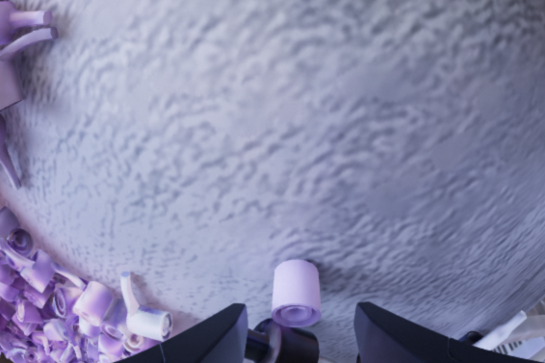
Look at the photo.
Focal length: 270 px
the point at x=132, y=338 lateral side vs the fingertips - left
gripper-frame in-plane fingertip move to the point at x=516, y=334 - right: 26.2 centimeters, then down: 17.5 centimeters
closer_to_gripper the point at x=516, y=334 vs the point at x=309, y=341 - the point at x=309, y=341
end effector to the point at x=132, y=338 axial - 2.2 centimeters
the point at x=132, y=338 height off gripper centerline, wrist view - down: 5.1 centimeters
